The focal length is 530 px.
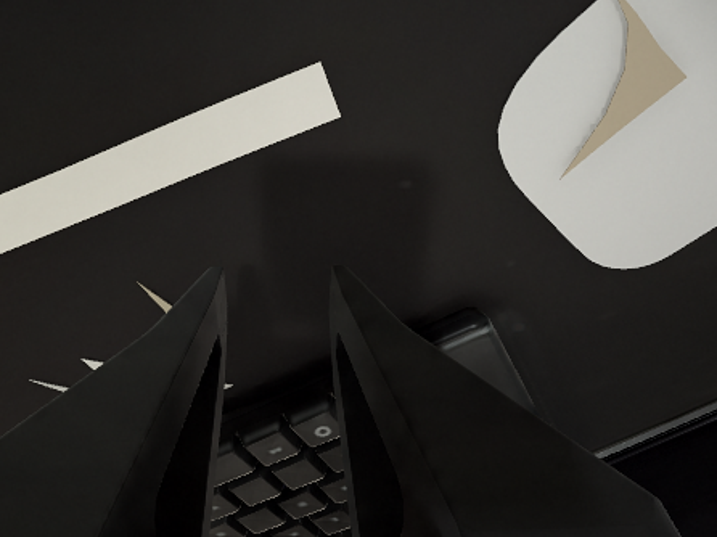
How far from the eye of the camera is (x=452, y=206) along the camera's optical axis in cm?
14.9

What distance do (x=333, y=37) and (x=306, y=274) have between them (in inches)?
2.64

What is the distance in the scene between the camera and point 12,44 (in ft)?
0.338

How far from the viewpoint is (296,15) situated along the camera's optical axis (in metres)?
0.110

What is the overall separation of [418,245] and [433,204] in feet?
0.045

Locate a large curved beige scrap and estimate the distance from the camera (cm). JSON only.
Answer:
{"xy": [642, 82], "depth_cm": 13.1}

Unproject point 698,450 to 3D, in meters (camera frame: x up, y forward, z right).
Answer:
(-0.072, 0.232, 0.134)

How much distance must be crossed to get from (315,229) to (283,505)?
4.56 inches

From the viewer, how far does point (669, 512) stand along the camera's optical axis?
8.90 inches

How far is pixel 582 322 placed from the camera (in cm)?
18.8

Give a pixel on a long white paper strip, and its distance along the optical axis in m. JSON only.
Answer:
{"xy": [229, 134], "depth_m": 0.123}

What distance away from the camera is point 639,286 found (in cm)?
18.1

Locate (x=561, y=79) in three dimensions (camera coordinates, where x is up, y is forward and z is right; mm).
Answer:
(45, 130, 47)

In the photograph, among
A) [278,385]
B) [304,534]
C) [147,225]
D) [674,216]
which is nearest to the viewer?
[147,225]

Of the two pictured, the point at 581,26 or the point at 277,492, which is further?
the point at 277,492

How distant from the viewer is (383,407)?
0.070m

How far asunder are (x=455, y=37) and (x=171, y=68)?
6.4 centimetres

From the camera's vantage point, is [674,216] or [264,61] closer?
[264,61]

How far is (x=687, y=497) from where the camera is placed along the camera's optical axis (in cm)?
22.6
